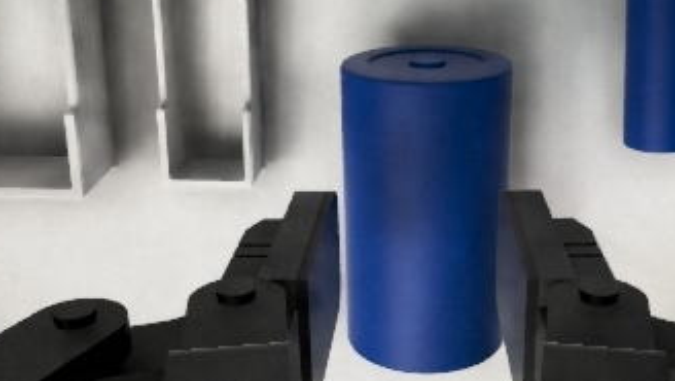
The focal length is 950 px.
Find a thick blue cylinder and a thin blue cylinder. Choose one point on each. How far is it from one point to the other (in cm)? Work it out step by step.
Thick blue cylinder: pixel (435, 143), depth ~ 16.8 cm
Thin blue cylinder: pixel (657, 42), depth ~ 17.9 cm
Gap in the image plane ~ 4.7 cm
Depth gap = 17.9 - 16.8 = 1.1 cm
Total distance = sqrt(gap in the image plane**2 + depth gap**2) = sqrt(4.7**2 + 1.1**2) = 4.8 cm
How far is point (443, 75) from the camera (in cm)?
17.1
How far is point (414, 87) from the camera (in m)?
0.164
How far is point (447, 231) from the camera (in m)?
0.174
